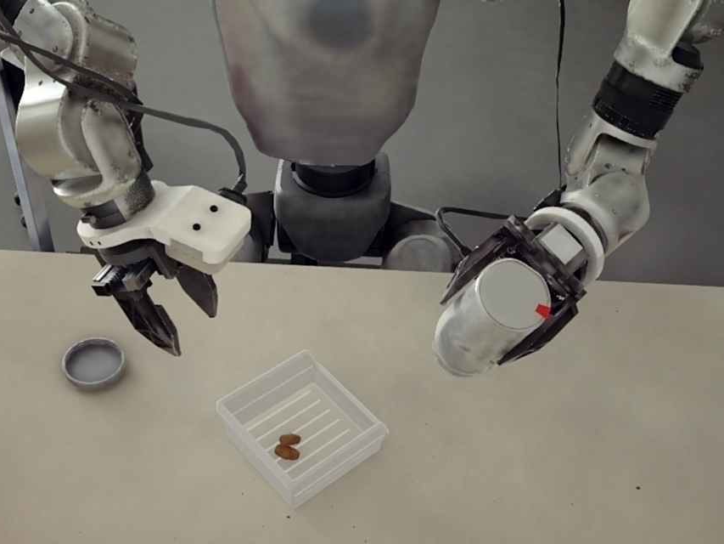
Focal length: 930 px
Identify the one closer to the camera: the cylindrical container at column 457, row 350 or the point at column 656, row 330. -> cylindrical container at column 457, row 350
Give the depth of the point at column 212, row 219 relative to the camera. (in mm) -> 608
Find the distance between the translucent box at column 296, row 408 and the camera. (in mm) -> 782
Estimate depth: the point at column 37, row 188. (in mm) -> 1688
